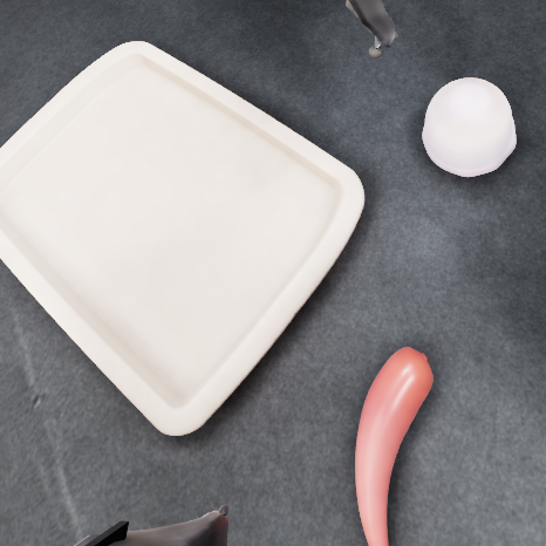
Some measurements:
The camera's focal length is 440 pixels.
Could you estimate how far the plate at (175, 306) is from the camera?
0.247 meters
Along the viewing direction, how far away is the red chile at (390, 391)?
0.183 meters
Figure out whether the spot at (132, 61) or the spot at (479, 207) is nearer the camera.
The spot at (479, 207)
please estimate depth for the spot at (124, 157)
0.280 meters
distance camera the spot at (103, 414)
0.251 meters
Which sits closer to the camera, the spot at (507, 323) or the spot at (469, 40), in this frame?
The spot at (507, 323)
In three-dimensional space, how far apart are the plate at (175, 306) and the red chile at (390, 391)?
0.116 meters
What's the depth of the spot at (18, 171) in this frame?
0.300 meters
